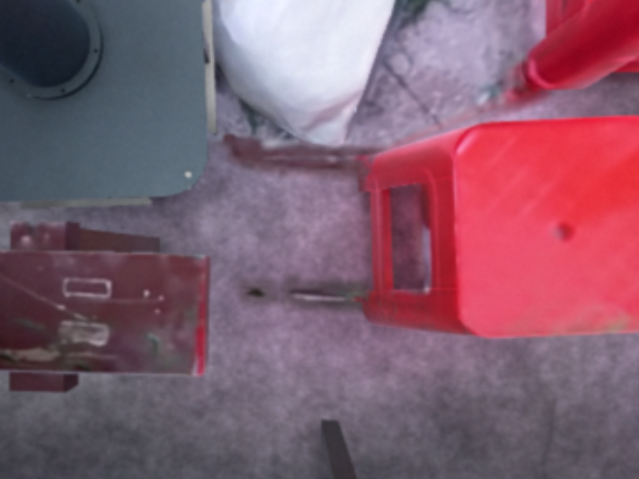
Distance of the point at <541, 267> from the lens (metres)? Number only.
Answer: 0.639
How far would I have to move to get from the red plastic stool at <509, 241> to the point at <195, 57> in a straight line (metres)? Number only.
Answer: 0.580
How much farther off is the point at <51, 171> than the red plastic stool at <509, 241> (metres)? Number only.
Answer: 0.142
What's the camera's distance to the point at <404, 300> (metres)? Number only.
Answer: 0.823
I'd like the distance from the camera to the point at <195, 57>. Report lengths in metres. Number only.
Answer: 0.804
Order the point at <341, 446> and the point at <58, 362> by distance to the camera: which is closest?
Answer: point at <58, 362>
